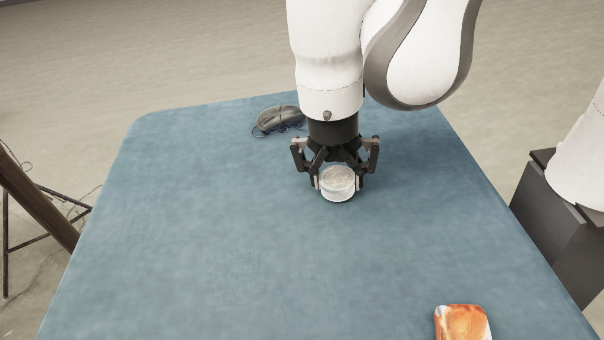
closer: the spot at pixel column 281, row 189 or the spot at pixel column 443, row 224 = spot at pixel column 443, row 224
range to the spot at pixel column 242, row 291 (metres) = 0.500
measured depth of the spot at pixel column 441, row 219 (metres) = 0.548
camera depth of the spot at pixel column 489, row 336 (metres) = 0.396
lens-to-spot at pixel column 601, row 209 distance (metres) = 0.515
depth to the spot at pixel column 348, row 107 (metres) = 0.451
